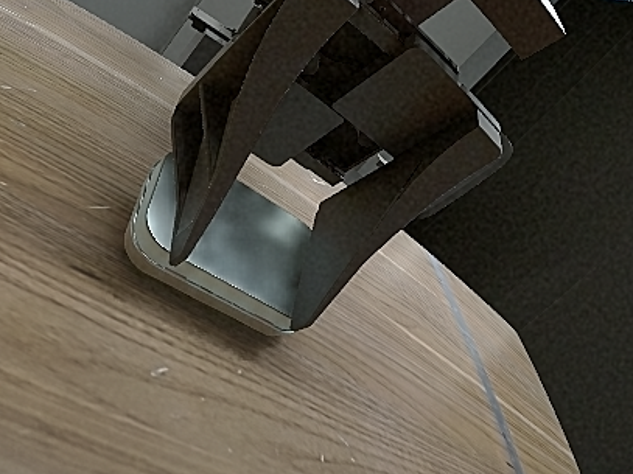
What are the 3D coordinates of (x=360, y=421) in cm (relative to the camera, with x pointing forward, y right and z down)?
(25.5, 2.4, 9.3)

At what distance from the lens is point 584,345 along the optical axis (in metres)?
1.782

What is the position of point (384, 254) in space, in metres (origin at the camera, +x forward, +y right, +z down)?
(0.486, 0.064, 0.015)

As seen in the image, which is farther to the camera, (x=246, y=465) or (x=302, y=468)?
(x=302, y=468)

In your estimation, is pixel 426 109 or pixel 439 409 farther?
pixel 439 409

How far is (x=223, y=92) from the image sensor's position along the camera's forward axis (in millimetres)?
220

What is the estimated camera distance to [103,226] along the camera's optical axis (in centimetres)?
21.8

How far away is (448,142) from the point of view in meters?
0.219

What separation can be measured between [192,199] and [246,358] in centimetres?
7.4

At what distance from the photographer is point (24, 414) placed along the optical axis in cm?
12.7

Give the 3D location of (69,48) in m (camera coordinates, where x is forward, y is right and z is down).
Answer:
(0.332, -0.169, -0.142)

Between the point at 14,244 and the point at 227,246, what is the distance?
9.1 cm

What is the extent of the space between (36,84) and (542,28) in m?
0.264

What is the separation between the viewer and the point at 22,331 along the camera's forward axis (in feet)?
0.484

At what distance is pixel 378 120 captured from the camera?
230mm

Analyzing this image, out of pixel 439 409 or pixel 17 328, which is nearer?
pixel 17 328

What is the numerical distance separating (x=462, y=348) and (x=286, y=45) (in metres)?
0.363

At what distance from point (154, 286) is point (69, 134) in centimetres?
10.5

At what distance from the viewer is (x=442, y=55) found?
0.212 m

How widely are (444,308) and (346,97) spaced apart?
1.098ft

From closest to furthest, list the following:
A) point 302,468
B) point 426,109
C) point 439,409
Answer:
point 302,468 → point 426,109 → point 439,409

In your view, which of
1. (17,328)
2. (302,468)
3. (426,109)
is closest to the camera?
(17,328)

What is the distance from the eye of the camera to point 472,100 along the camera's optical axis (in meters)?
0.213
